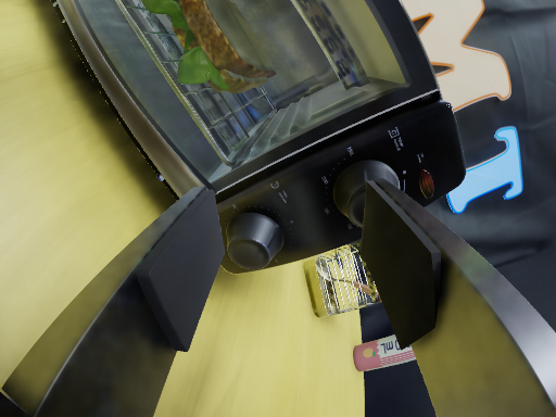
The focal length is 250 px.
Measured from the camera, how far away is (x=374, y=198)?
6.2cm

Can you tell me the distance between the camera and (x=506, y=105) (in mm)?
419

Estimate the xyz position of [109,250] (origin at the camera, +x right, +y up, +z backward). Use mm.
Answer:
(-105, -26, -126)

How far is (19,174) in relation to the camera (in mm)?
81

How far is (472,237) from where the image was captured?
25.46 inches

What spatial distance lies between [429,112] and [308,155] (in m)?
0.068

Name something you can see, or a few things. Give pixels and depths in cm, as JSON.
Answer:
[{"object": "wire utensil basket", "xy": [324, 292], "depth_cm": 40.7}]

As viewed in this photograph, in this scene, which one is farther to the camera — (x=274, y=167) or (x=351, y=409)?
(x=351, y=409)

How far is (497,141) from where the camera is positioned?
489 millimetres

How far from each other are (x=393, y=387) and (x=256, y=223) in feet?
2.880

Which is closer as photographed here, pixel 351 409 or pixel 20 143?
pixel 20 143

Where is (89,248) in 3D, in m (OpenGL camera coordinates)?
(-0.111, -0.023, -0.114)

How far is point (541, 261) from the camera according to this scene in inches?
22.32

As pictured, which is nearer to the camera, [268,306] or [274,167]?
[274,167]

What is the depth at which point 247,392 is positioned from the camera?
0.169 m

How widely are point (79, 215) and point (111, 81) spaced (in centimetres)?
8.3

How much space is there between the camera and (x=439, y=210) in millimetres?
634

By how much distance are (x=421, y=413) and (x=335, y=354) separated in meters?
0.574
